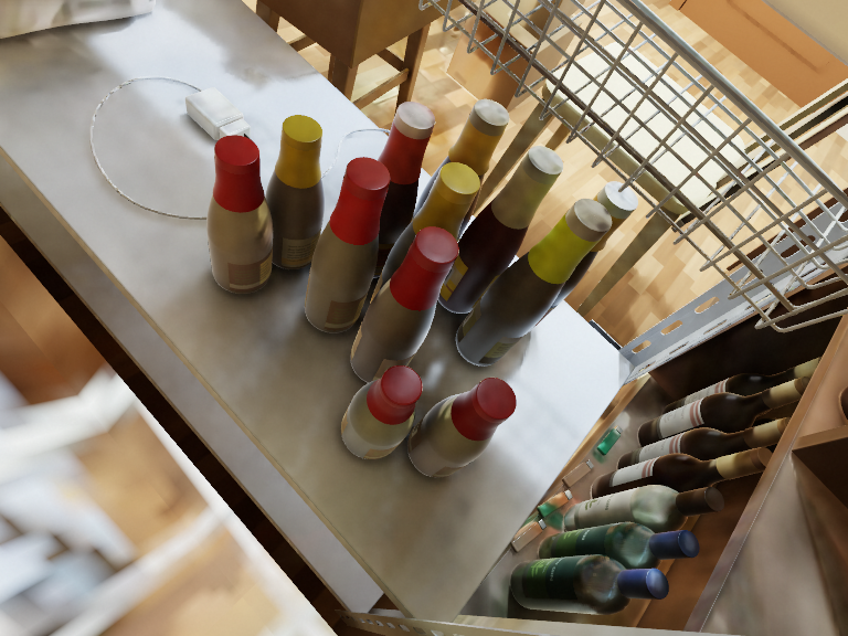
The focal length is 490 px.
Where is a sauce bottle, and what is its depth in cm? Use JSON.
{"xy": [332, 311], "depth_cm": 46.4}
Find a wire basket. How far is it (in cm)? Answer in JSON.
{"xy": [705, 71], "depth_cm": 24.3}
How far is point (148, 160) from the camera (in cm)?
54.4
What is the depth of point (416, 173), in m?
0.435
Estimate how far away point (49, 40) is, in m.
0.584
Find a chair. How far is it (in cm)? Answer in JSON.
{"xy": [628, 255], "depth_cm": 101.2}
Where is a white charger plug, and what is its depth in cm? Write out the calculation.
Pixel: (220, 126)
Opposite edges: (206, 132), (232, 104)
Size in pixels = sqrt((232 - 206)^2 + (132 - 104)^2) = 38 px
Actual size ≈ 4.6 cm
Depth = focal length * actual size / size in pixels = 490 * 4.6 / 38 = 59.3 cm
